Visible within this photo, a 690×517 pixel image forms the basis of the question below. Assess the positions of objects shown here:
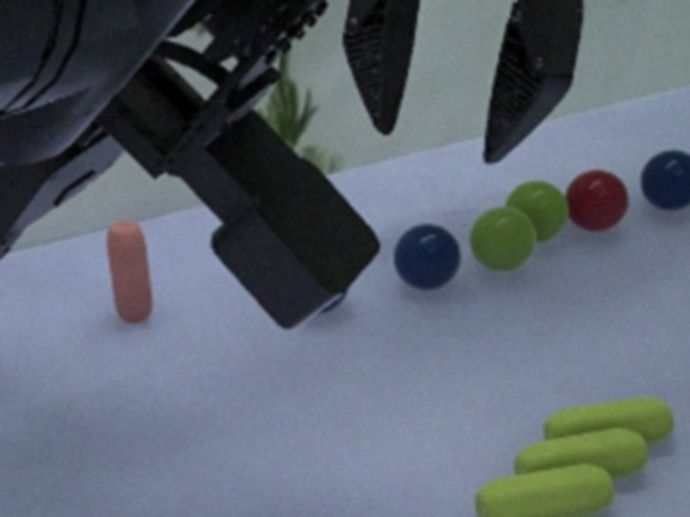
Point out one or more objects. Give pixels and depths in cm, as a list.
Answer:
- green ball (490, 238): 66.9 cm
- salmon pink cylinder (122, 243): 62.8 cm
- blue ball (437, 257): 65.3 cm
- red ball (595, 194): 70.7 cm

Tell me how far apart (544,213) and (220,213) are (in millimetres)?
284

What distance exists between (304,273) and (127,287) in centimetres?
21.3

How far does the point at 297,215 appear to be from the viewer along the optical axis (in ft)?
1.50

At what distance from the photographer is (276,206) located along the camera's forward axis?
452mm

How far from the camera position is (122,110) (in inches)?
17.78

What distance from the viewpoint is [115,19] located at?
32.2 centimetres

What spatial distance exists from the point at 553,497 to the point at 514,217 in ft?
0.69

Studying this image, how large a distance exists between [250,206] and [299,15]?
6.9cm

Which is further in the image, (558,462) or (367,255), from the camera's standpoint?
(558,462)

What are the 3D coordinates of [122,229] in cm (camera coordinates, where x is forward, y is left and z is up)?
(63.3, 11.0, 1.4)

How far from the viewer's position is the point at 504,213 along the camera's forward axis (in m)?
0.67

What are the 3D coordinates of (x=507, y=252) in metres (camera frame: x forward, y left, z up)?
(0.669, -0.083, 0.003)

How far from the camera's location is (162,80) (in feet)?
1.58

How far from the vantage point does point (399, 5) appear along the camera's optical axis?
65.6 cm

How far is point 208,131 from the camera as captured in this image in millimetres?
442
